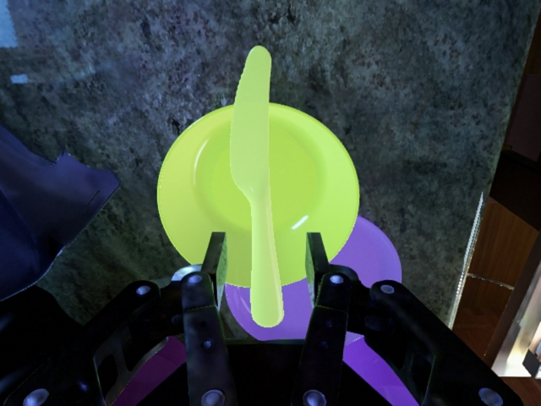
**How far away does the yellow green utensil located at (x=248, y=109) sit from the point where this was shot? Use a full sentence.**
From the viewpoint of this photo, the yellow green utensil located at (x=248, y=109) is 18.7 centimetres away.

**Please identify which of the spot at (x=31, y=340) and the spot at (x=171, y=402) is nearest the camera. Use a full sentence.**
Between the spot at (x=31, y=340) and the spot at (x=171, y=402), the one that comes first in depth is the spot at (x=171, y=402).

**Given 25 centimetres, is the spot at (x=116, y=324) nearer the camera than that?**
Yes

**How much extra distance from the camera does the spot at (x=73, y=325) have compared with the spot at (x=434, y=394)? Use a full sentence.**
From the camera, the spot at (x=73, y=325) is more distant than the spot at (x=434, y=394) by 31.8 centimetres.

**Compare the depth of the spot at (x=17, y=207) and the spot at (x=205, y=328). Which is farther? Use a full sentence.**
Seen from the camera, of the spot at (x=17, y=207) and the spot at (x=205, y=328) the further one is the spot at (x=17, y=207).

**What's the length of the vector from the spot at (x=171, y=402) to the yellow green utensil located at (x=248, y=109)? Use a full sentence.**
Measured point to point, the spot at (x=171, y=402) and the yellow green utensil located at (x=248, y=109) are 13.7 centimetres apart.

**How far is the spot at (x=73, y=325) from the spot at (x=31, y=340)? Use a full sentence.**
The real-world distance between the spot at (x=73, y=325) and the spot at (x=31, y=340) is approximately 4.6 centimetres.

